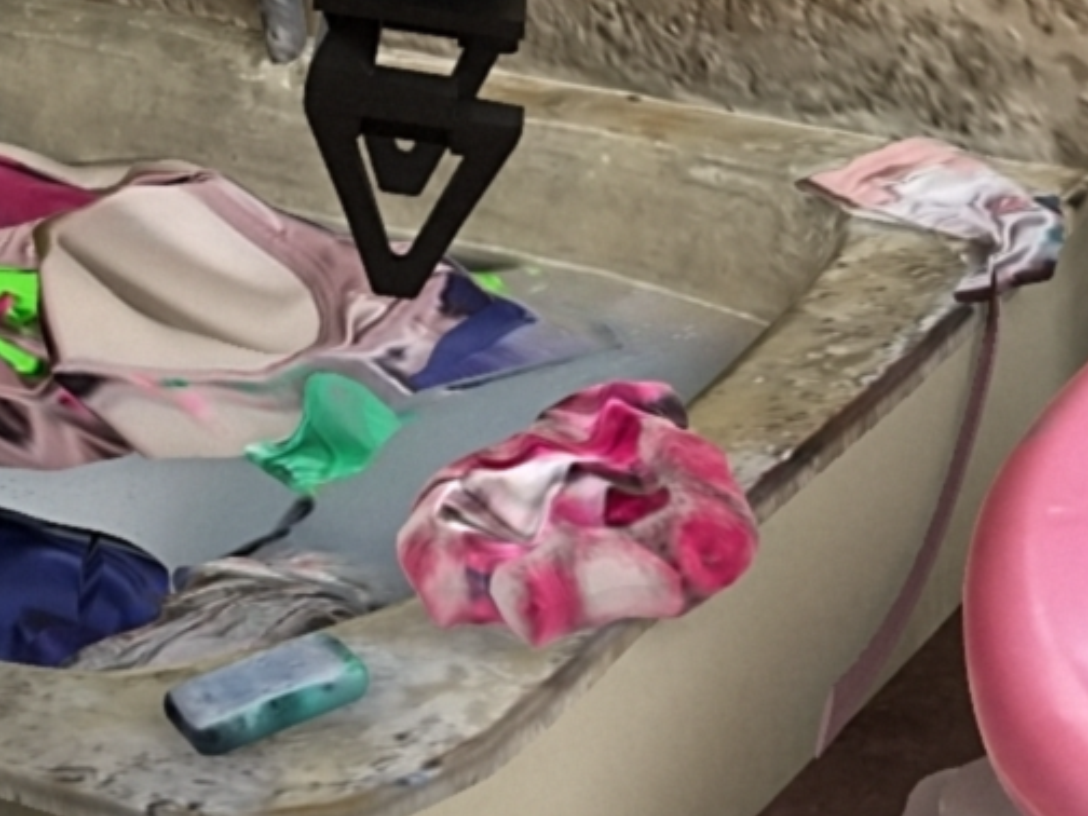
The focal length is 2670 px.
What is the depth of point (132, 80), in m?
1.39
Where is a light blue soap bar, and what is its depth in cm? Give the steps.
Position in the image: (268, 683)
Edges: (177, 728), (358, 656)
Size in the image = √((358 − 177)² + (728 − 656)²) = 195 px
Physical size ≈ 6.2 cm
Distance from the camera = focal length × physical size ÷ size in the image = 2670 × 6.2 ÷ 195 = 84.9 cm
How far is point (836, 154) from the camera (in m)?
1.24
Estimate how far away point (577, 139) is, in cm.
128.9
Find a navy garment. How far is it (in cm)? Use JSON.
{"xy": [536, 340], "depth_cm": 121.4}
